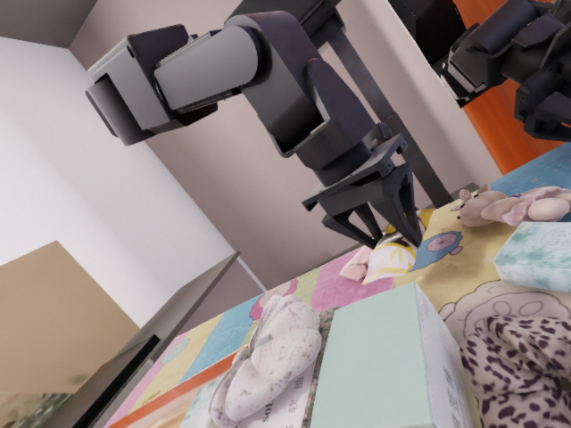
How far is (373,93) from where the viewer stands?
0.716m

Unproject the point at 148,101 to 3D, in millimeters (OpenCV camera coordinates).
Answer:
(-163, -134, 335)

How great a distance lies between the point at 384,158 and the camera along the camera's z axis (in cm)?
22.9

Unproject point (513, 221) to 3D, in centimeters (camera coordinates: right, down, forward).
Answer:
(20.4, 0.7, 25.2)

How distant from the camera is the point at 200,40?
260mm

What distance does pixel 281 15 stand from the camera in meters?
0.249

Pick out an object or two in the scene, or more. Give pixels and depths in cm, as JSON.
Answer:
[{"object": "beige teddy bear", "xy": [550, 199], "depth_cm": 22.9}, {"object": "white floral scrunchie", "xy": [286, 328], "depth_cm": 22.6}]

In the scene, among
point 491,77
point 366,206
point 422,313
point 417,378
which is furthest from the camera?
point 491,77

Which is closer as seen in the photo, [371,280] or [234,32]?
[234,32]

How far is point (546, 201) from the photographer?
22.9 centimetres

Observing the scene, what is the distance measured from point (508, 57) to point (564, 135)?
4.18 inches

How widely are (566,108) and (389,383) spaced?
31.4 centimetres

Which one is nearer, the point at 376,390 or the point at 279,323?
the point at 376,390

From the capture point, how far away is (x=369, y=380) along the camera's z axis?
15.2cm

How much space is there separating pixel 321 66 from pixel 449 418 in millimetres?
251

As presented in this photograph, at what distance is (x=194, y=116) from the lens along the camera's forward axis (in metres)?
0.357

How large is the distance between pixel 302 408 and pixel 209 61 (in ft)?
0.940

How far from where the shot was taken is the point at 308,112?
24.3 cm
